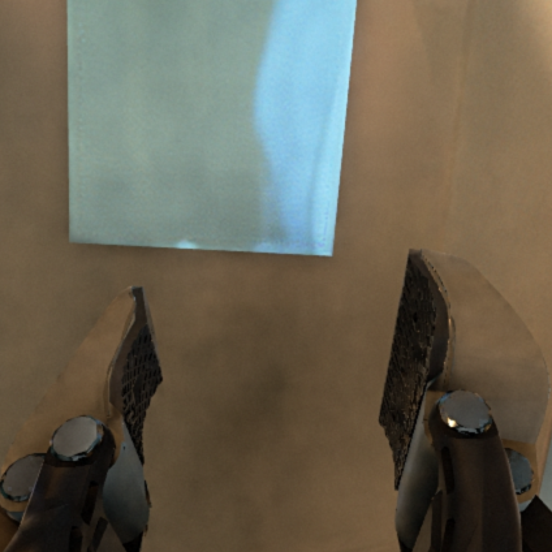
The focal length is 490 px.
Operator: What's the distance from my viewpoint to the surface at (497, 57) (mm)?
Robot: 170mm
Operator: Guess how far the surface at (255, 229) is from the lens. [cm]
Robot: 17.9cm
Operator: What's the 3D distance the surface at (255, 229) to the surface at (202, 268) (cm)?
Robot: 2.5cm
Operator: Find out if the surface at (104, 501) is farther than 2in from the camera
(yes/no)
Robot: Yes
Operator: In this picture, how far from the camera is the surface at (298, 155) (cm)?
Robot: 17.2cm
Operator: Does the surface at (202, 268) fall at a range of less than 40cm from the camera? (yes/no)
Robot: Yes
